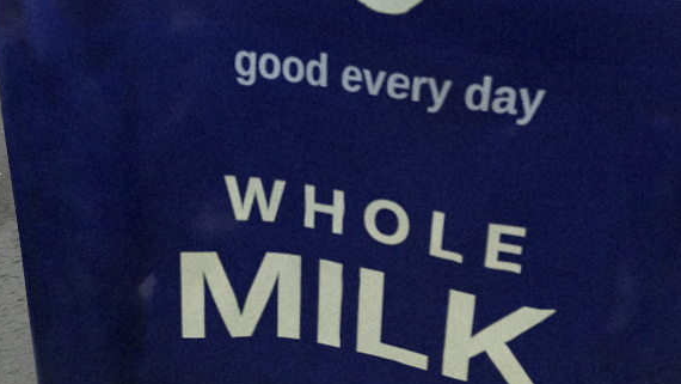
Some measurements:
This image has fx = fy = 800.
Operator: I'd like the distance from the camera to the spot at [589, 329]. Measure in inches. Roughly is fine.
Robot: 3
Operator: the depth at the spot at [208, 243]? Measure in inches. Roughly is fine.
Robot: 3
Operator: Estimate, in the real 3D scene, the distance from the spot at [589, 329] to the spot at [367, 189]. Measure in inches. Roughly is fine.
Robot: 1
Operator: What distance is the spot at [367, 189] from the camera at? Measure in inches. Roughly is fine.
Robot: 3
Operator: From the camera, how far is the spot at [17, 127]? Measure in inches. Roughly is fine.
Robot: 3
